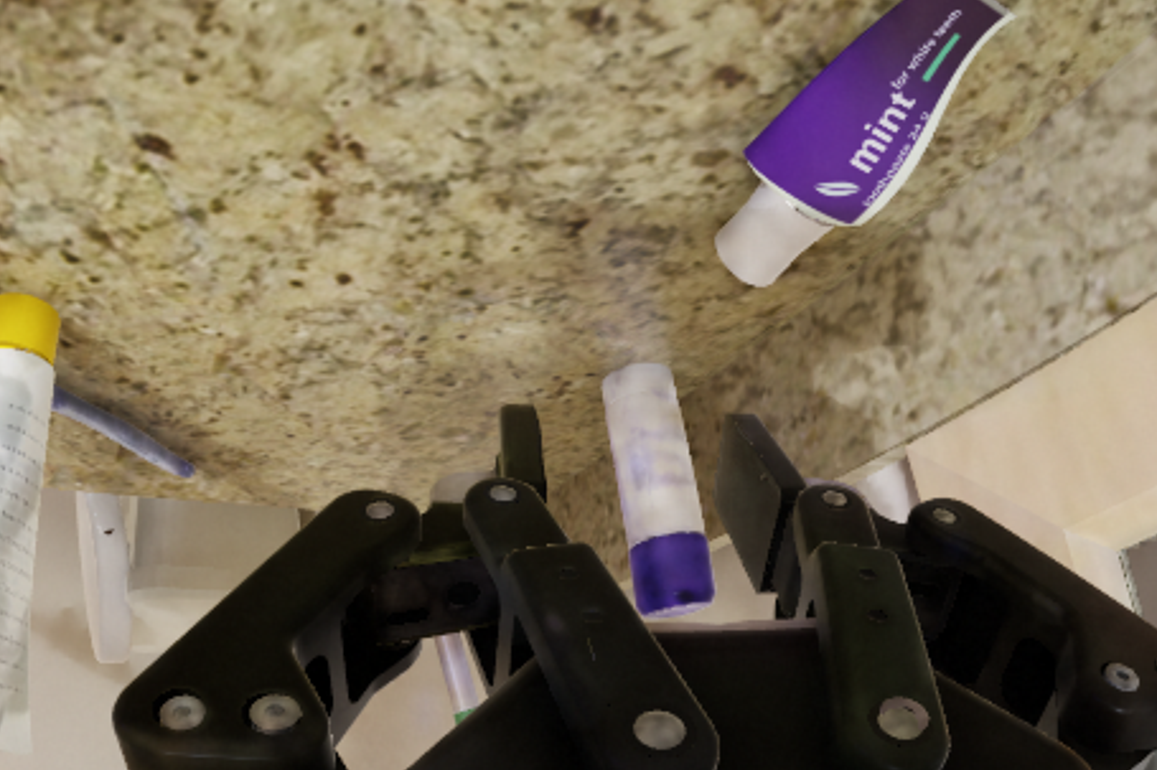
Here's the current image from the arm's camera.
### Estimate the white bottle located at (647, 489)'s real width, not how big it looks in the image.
0.034m

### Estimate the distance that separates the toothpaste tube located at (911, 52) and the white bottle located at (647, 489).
0.214m

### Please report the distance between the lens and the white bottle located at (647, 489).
0.358m

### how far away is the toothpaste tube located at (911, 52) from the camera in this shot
0.205m

